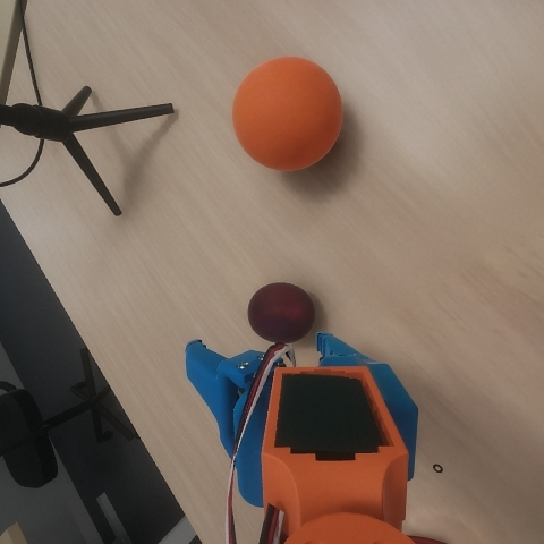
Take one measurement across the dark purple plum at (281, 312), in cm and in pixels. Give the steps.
Real size ≈ 5.4 cm
Edge pixels: (247, 312), (316, 312)
Size in the image = 316 − 247 = 69 px
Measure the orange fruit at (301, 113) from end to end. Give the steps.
Real size ≈ 6.9 cm
Edge pixels: (232, 113), (341, 113)
Size in the image = 341 − 232 = 109 px
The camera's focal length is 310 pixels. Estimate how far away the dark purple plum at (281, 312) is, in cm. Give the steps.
Depth = focal length × real size ÷ size in the image = 310 × 5.4 ÷ 69 = 24.3 cm
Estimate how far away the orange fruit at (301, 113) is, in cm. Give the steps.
Depth = focal length × real size ÷ size in the image = 310 × 6.9 ÷ 109 = 19.6 cm
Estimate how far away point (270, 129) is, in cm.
18.8
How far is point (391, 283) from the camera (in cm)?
23.5
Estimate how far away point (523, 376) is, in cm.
20.3
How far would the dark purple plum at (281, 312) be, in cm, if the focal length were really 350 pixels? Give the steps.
Depth = focal length × real size ÷ size in the image = 350 × 5.4 ÷ 69 = 27.4 cm
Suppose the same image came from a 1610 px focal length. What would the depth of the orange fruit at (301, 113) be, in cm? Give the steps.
Depth = focal length × real size ÷ size in the image = 1610 × 6.9 ÷ 109 = 101.9 cm
